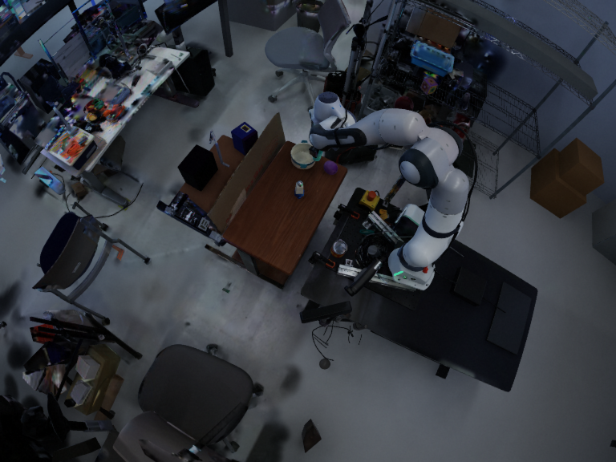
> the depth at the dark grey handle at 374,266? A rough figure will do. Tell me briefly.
129 centimetres.
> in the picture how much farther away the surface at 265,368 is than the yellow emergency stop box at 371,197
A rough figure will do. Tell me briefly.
The surface at 265,368 sits 45 centimetres further back.
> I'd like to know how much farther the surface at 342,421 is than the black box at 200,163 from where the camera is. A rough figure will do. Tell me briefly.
Just about 35 centimetres.
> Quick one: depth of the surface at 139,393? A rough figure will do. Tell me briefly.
I'd say 128 centimetres.
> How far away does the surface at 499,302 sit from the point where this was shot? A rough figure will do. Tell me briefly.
Roughly 136 centimetres.
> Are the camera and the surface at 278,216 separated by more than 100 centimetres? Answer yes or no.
yes
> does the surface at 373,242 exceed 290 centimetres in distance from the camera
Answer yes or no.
no
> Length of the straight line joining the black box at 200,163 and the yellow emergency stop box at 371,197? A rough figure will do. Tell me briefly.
My estimate is 82 centimetres.
